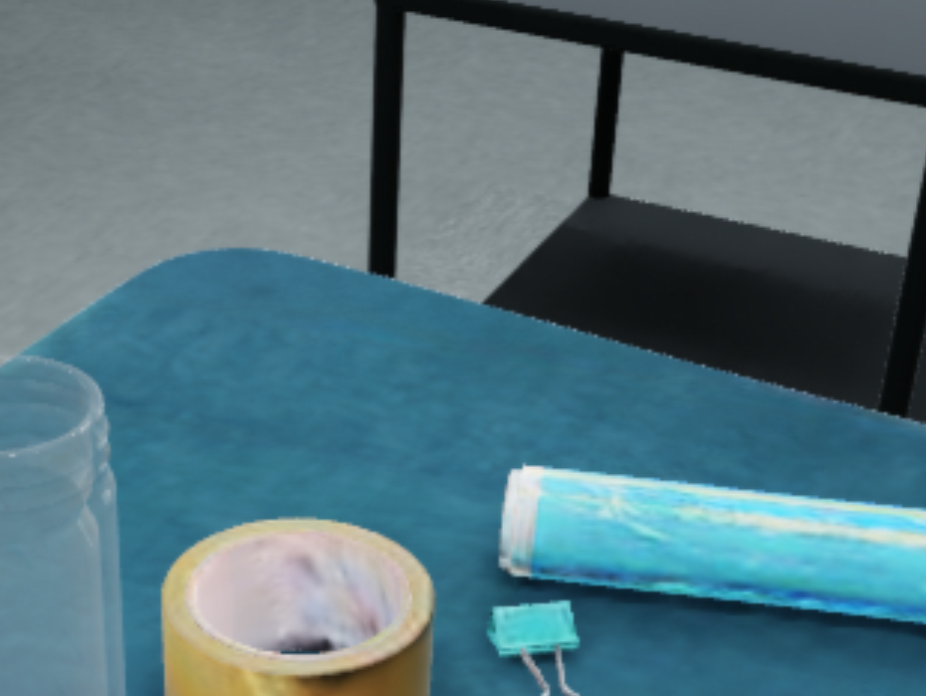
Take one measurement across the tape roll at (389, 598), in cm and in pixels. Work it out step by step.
Actual span ~ 9.8 cm
Edges: (165, 657), (433, 657)
Span in pixels = 433 - 165 = 268 px
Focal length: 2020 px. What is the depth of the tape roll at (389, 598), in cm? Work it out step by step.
Distance from the camera = focal length * actual span / span in pixels = 2020 * 9.8 / 268 = 73.9 cm
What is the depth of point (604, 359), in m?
1.01
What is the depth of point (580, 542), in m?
0.82
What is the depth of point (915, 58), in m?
1.31
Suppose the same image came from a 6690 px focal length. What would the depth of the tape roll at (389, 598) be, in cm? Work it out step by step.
Distance from the camera = focal length * actual span / span in pixels = 6690 * 9.8 / 268 = 244.6 cm
